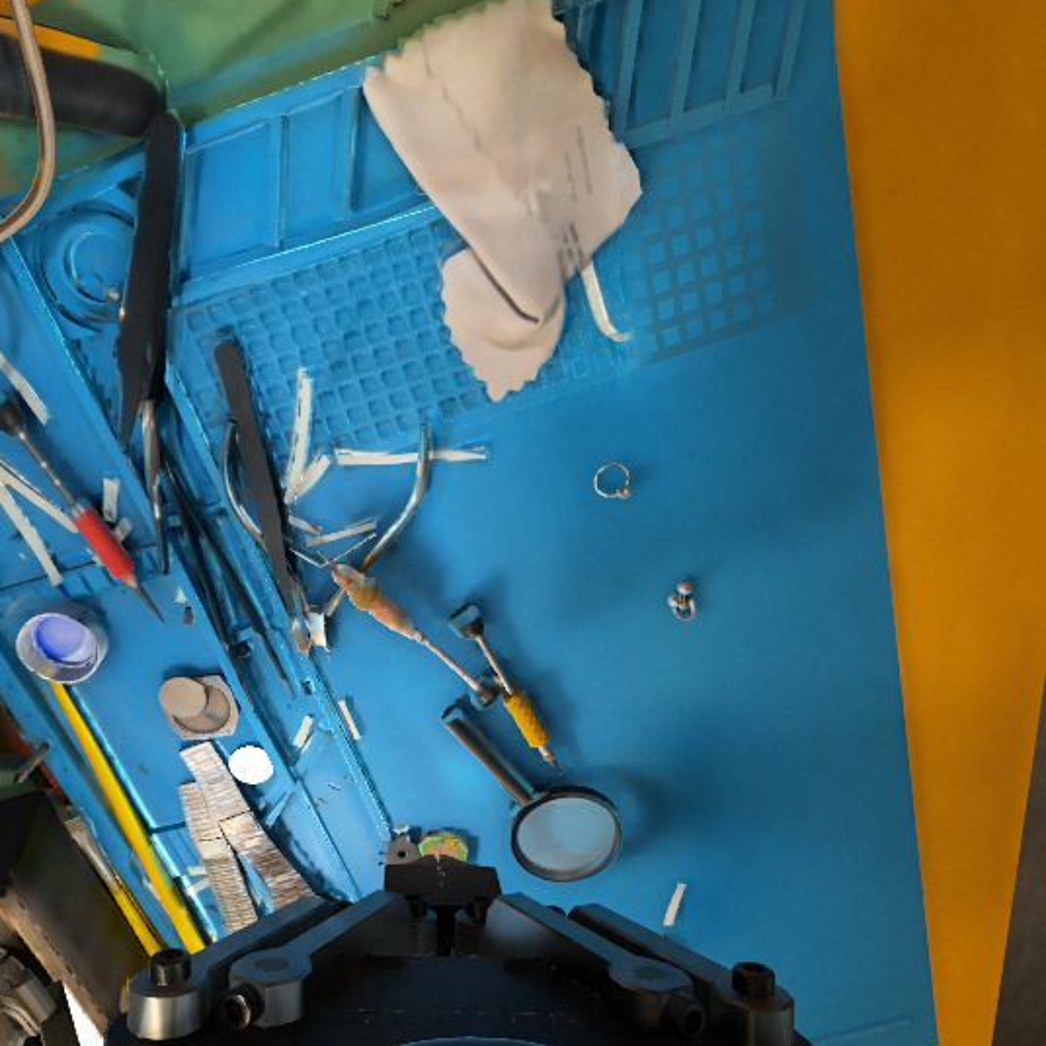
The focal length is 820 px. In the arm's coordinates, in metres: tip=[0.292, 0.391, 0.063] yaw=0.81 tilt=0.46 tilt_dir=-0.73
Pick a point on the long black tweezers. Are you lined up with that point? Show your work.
Long black tweezers: at (186, 514)
Where the gripper would land: (423, 642)
Offset right in the image: about -0.088 m
Offset up in the image: about 0.057 m
Image right, in the arm's axes = (cos(yaw), sin(yaw)) = (cos(0.81), sin(0.81)) = (0.689, 0.724)
Image up, in the arm's axes = (-sin(yaw), cos(yaw)) = (-0.724, 0.689)
Move = offset right * image right + offset up * image up = -0.088 * (0.689, 0.724) + 0.057 * (-0.724, 0.689) = (-0.102, -0.024) m
Target = tip + move = (0.292, 0.391) + (-0.102, -0.024) = (0.190, 0.367) m
Length of the move = sqrt((-0.102)^2 + (-0.024)^2) = 0.105 m
Lined up (within 0.02 m)? 0.105 >= 0.02, so no
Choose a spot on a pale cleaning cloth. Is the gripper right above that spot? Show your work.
Pale cleaning cloth: at (506, 172)
Where the gripper would land: (423, 642)
Offset right in the image: about 0.020 m
Offset up in the image: about 0.170 m
Image right, in the arm's axes = (cos(yaw), sin(yaw)) = (cos(0.81), sin(0.81)) = (0.689, 0.724)
Image up, in the arm's axes = (-sin(yaw), cos(yaw)) = (-0.724, 0.689)
Move = offset right * image right + offset up * image up = 0.020 * (0.689, 0.724) + 0.170 * (-0.724, 0.689) = (-0.109, 0.132) m
Target = tip + move = (0.292, 0.391) + (-0.109, 0.132) = (0.183, 0.523) m
Length of the move = sqrt((-0.109)^2 + 0.132^2) = 0.171 m
Lined up (within 0.02 m)? 0.171 >= 0.02, so no
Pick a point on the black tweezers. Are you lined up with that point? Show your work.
Black tweezers: at (157, 184)
Where the gripper would land: (423, 642)
Offset right in the image: about -0.087 m
Offset up in the image: about 0.163 m
Image right, in the arm's axes = (cos(yaw), sin(yaw)) = (cos(0.81), sin(0.81)) = (0.689, 0.724)
Image up, in the arm's axes = (-sin(yaw), cos(yaw)) = (-0.724, 0.689)
Move = offset right * image right + offset up * image up = -0.087 * (0.689, 0.724) + 0.163 * (-0.724, 0.689) = (-0.178, 0.049) m
Target = tip + move = (0.292, 0.391) + (-0.178, 0.049) = (0.114, 0.440) m
Length of the move = sqrt((-0.178)^2 + 0.049^2) = 0.185 m
Lined up (within 0.02 m)? 0.185 >= 0.02, so no
